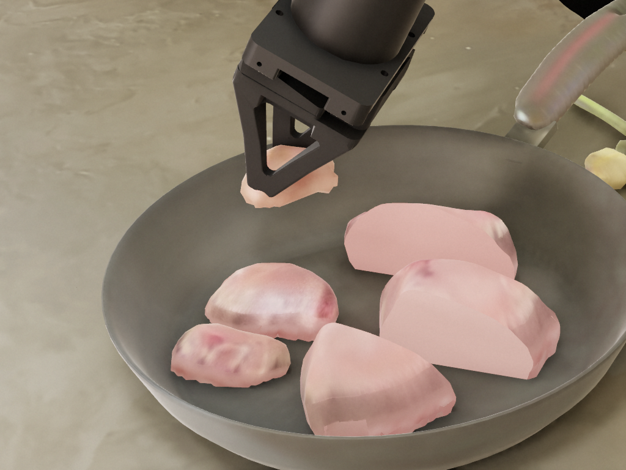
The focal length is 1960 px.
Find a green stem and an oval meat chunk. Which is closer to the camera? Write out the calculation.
Green stem: pixel (609, 119), depth ≈ 113.1 cm
Oval meat chunk: pixel (244, 354), depth ≈ 94.9 cm
Comparison: 94.9 < 113.1
Answer: oval meat chunk
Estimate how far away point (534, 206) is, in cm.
103.7
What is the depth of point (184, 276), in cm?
102.1
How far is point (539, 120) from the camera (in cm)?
106.0
